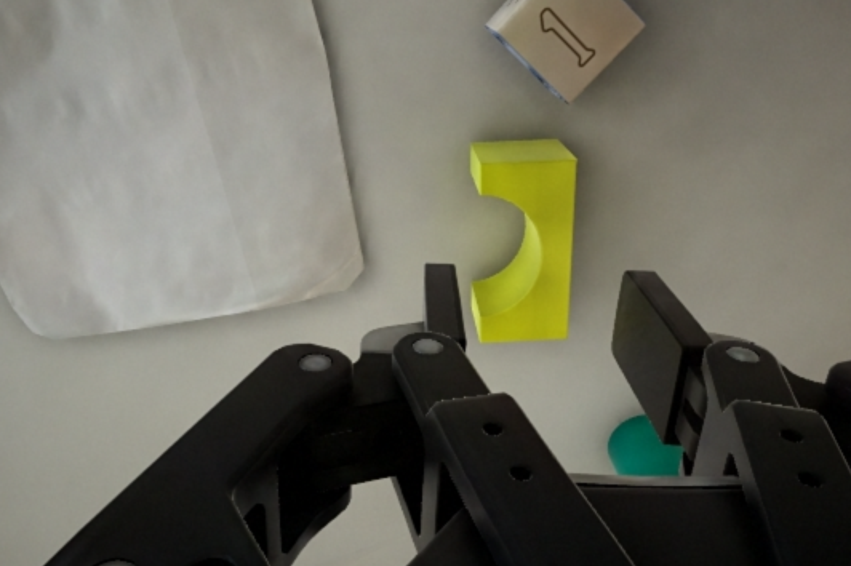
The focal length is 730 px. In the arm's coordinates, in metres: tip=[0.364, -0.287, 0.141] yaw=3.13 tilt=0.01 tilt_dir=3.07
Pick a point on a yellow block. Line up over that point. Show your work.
Yellow block: at (546, 272)
Where the gripper would land: (487, 198)
Error right in the image ≈ 0.017 m
Error up in the image ≈ -0.015 m
Image right, in the arm's axes = (cos(yaw), sin(yaw)) = (cos(3.13), sin(3.13)) = (-1.000, 0.012)
Image up, in the arm's axes = (-sin(yaw), cos(yaw)) = (-0.012, -1.000)
Move = error right × image right + error up × image up = 0.017 × (-1.000, 0.012) + (-0.015) × (-0.012, -1.000) = (-0.017, 0.015) m
Goal = tip + move = (0.364, -0.287) + (-0.017, 0.015) = (0.347, -0.272) m
Distance to move = √((-0.017)² + 0.015²) = 0.023 m
Lined up to begin with (within 0.02 m)? 0.023 ≥ 0.02, so no
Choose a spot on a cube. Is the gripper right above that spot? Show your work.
Cube: at (560, 45)
Where the gripper would land: (487, 198)
Error right in the image ≈ 0.013 m
Error up in the image ≈ 0.054 m
Image right, in the arm's axes = (cos(yaw), sin(yaw)) = (cos(3.13), sin(3.13)) = (-1.000, 0.012)
Image up, in the arm's axes = (-sin(yaw), cos(yaw)) = (-0.012, -1.000)
Move = error right × image right + error up × image up = 0.013 × (-1.000, 0.012) + 0.054 × (-0.012, -1.000) = (-0.014, -0.054) m
Goal = tip + move = (0.364, -0.287) + (-0.014, -0.054) = (0.350, -0.341) m
Distance to move = √((-0.014)² + (-0.054)²) = 0.056 m
Lined up (within 0.02 m)? 0.056 ≥ 0.02, so no
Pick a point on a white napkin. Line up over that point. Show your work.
White napkin: at (115, 192)
Where the gripper would land: (487, 198)
Error right in the image ≈ -0.124 m
Error up in the image ≈ 0.000 m
Image right, in the arm's axes = (cos(yaw), sin(yaw)) = (cos(3.13), sin(3.13)) = (-1.000, 0.012)
Image up, in the arm's axes = (-sin(yaw), cos(yaw)) = (-0.012, -1.000)
Move = error right × image right + error up × image up = -0.124 × (-1.000, 0.012) + 0.000 × (-0.012, -1.000) = (0.124, -0.001) m
Goal = tip + move = (0.364, -0.287) + (0.124, -0.001) = (0.488, -0.288) m
Distance to move = √(0.124² + (-0.001)²) = 0.124 m
Lined up to begin with (within 0.02 m)? 0.124 ≥ 0.02, so no
